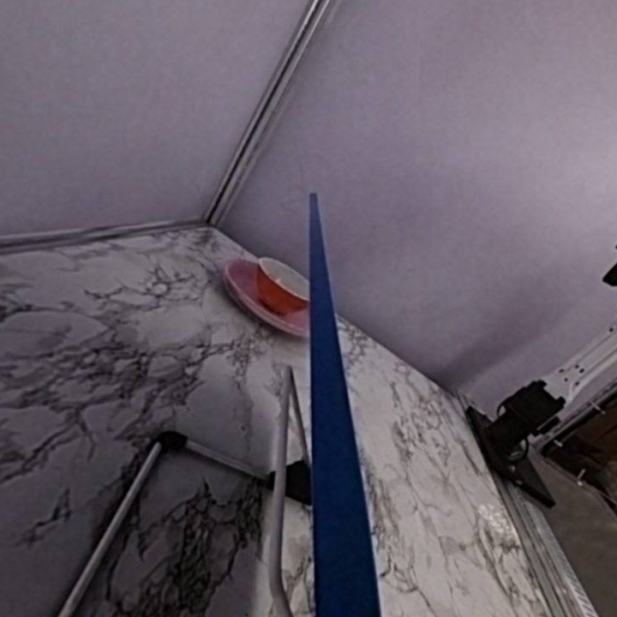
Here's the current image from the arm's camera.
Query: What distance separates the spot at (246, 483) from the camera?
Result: 289 millimeters.
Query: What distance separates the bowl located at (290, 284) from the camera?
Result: 673 millimeters.
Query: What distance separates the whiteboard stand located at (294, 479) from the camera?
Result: 289 millimeters.
